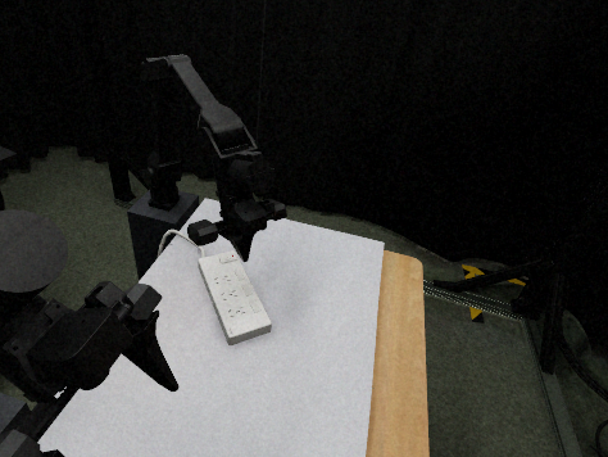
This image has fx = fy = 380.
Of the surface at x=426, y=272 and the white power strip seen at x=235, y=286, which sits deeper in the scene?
The surface at x=426, y=272 is the more distant one.
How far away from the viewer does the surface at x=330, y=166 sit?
Approximately 1.98 m.
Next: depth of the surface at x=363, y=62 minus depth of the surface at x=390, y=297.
I'd say 0.75 m.
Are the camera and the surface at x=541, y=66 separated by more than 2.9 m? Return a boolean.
False
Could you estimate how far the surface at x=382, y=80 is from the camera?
1.69 m.
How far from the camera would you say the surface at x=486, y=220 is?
About 1.87 m.
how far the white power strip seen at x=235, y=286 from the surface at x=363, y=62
Approximately 1.27 m.
